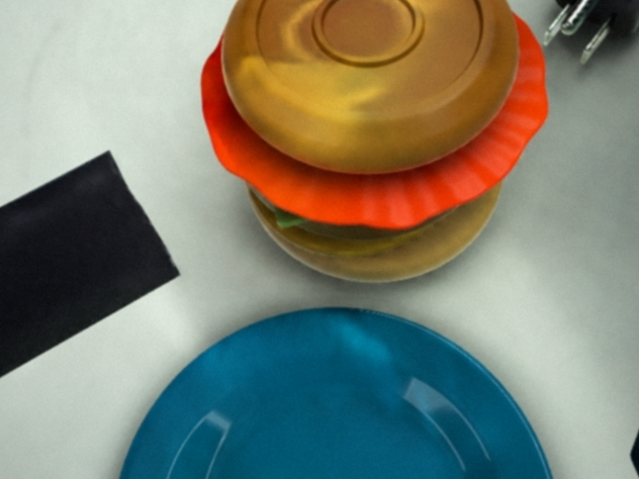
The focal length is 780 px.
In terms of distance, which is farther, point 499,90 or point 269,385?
point 269,385

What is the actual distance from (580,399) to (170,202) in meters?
0.123

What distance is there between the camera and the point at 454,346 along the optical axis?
189 millimetres

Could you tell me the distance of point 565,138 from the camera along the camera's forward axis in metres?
0.228

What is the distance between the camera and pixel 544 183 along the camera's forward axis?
0.728 ft

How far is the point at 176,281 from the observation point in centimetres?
21.4

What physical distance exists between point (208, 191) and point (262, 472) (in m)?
0.083

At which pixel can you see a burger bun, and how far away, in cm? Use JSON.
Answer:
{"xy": [345, 17], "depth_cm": 16.8}

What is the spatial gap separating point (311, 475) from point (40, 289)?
9.2 centimetres

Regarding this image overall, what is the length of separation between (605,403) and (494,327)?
0.103 feet

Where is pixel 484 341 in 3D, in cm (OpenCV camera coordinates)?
(4.2, 2.6, 20.1)

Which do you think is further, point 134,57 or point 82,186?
point 134,57

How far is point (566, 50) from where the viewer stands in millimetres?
244

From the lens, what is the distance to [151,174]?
23.1 centimetres

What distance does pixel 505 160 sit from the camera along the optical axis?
0.168 metres

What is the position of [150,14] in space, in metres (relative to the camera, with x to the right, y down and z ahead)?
(-0.058, -0.076, 0.262)

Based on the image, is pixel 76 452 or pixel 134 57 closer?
pixel 76 452

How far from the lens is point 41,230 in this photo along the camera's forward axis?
22.4 centimetres
